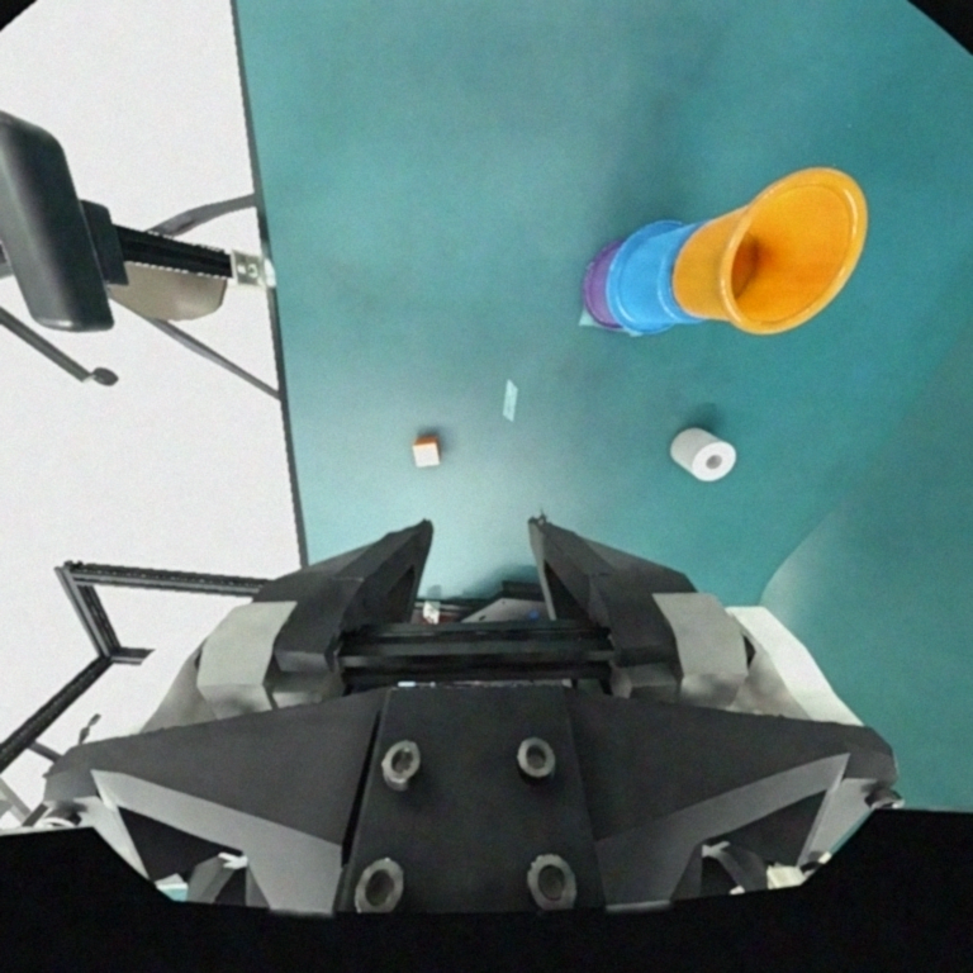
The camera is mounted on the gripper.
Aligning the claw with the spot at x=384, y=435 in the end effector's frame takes 11 centimetres to the left and 4 centimetres down.
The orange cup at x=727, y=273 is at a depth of 15 centimetres.
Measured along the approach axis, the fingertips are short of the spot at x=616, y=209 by 25 centimetres.
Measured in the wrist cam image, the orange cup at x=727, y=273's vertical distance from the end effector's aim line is 10 centimetres up.
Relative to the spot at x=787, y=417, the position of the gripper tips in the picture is lower.
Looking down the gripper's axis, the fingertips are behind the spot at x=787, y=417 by 25 centimetres.
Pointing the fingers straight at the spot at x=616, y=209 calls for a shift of 12 centimetres to the right and 17 centimetres up.
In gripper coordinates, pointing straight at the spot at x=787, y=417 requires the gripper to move down.
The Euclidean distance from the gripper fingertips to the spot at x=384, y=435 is 27 centimetres.
